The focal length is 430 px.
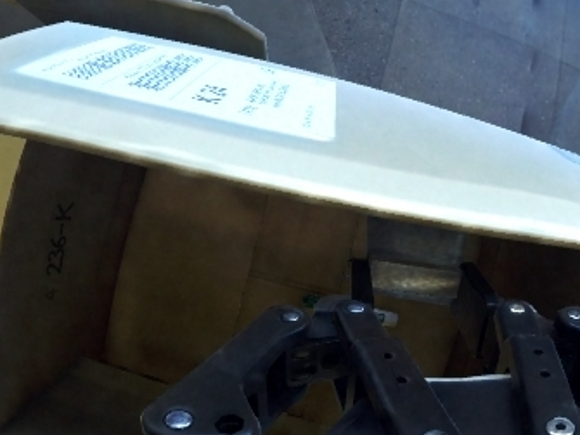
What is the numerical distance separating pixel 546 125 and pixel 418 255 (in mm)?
1404

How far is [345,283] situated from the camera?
53.0 centimetres

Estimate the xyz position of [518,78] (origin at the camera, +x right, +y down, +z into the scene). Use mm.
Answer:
(759, -454, 1254)

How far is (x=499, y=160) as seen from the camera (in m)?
0.190

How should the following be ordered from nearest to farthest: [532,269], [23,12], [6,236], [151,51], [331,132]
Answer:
1. [331,132]
2. [151,51]
3. [6,236]
4. [532,269]
5. [23,12]

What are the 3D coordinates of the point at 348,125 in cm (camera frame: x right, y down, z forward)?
(2.6, -4.1, 18.8)

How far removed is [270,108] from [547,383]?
0.500ft

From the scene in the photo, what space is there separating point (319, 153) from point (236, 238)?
1.269ft

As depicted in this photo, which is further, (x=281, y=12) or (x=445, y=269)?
(x=281, y=12)

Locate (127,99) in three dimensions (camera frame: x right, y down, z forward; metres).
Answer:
(-0.066, -0.046, 0.162)

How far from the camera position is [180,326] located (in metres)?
0.532

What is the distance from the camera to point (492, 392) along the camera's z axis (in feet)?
0.282

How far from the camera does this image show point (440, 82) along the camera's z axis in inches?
49.39

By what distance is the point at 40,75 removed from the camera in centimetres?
16.8

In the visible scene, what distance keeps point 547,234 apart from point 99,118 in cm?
15.5

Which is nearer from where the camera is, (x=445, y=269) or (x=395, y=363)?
(x=395, y=363)

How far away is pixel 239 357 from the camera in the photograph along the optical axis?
99 mm

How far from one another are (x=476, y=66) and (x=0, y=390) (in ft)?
4.684

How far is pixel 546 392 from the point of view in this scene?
75 mm

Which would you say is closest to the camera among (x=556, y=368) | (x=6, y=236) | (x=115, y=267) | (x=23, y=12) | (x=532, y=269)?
(x=556, y=368)

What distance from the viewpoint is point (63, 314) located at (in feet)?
1.271

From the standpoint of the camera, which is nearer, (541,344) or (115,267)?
(541,344)

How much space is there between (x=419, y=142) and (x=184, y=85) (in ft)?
0.365
